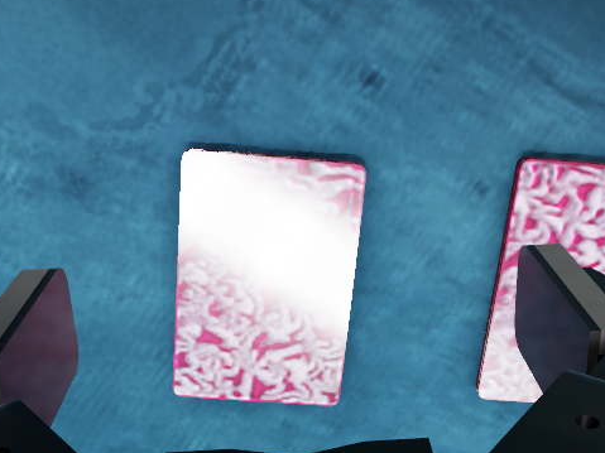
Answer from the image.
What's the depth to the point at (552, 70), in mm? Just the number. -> 246
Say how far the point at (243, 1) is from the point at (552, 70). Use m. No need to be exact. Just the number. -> 0.10
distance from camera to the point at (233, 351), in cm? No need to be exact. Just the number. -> 27
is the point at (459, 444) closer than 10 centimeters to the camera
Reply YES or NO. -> NO
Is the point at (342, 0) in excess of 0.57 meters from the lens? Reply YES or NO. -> NO
